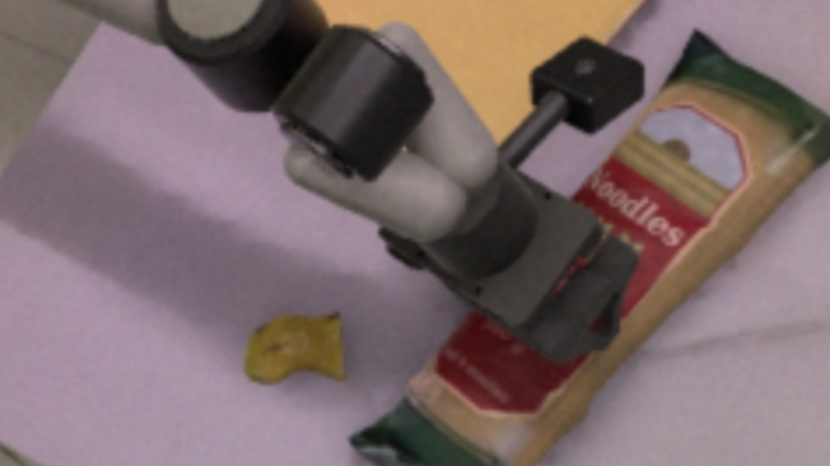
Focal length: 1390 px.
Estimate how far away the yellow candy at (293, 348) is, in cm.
82.3
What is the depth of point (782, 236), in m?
0.77
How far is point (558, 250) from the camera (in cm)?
65.7
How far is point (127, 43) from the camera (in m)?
0.92
